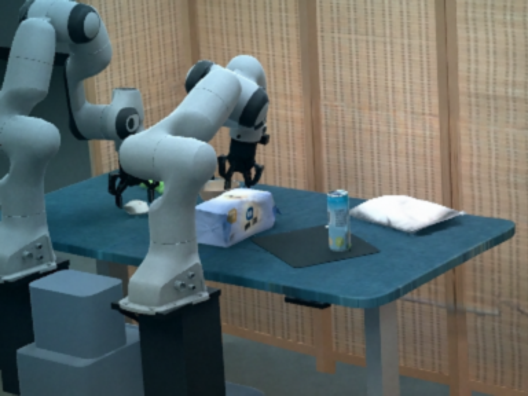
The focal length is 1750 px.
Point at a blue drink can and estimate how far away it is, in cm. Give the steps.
Position in the image: (338, 208)
Opposite edges: (337, 189), (340, 251)
Apparent size = sqrt((340 - 337)^2 + (251 - 189)^2) = 62 px
True size: about 15.8 cm
Distance from the camera = focal length * true size / apparent size = 1750 * 15.8 / 62 = 446.0 cm
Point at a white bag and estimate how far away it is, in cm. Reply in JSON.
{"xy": [417, 211], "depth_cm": 464.5}
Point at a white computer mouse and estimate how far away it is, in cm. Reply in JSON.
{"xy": [131, 208], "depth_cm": 488.3}
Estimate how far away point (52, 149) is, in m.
4.318
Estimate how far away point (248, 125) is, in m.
4.333
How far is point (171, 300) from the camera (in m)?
4.096
